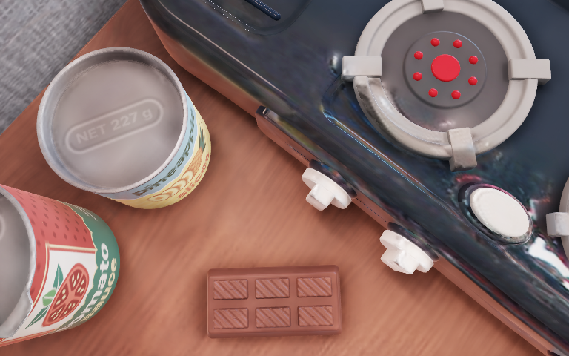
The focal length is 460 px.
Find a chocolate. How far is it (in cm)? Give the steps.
Location: (298, 298)
Edges: (207, 303), (340, 299)
Size in the image = √((340 - 207)² + (303 - 299)²) = 133 px
True size ≈ 6.5 cm
Distance from the camera = focal length · true size / size in the image = 460 · 6.5 / 133 = 22.5 cm
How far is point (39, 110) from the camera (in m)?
0.200
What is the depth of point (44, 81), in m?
0.273
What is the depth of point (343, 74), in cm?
20.8
